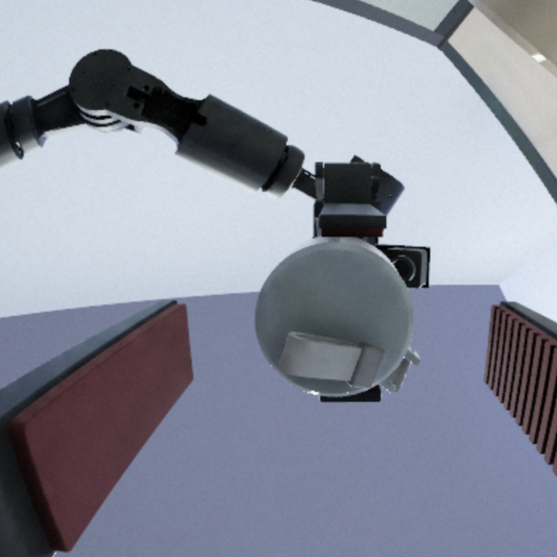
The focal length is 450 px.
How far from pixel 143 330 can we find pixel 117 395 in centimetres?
1.8

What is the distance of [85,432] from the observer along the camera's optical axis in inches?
2.46

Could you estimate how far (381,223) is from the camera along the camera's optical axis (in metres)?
0.15

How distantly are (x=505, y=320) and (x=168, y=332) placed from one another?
79mm

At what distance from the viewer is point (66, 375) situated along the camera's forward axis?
0.211ft

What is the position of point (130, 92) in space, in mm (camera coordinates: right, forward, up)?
(-154, 426, 195)

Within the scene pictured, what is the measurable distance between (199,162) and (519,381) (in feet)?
1.33

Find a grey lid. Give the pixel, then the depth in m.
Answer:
[308,313], 0.142 m

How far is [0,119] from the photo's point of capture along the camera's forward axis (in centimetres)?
40.7

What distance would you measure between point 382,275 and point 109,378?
3.59 inches

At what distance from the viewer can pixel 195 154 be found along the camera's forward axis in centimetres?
43.2

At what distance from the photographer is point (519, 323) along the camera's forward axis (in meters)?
0.09

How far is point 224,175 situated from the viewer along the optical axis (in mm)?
453

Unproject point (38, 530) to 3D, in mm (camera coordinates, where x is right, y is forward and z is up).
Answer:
(-35, 50, -32)

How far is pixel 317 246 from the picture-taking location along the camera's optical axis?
0.14 meters
